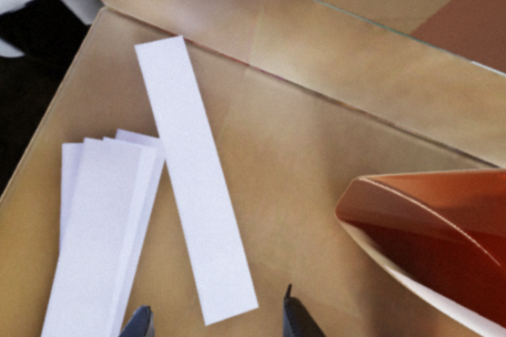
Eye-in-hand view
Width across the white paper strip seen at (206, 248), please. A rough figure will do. 2 centimetres
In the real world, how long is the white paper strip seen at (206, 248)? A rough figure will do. 10 centimetres
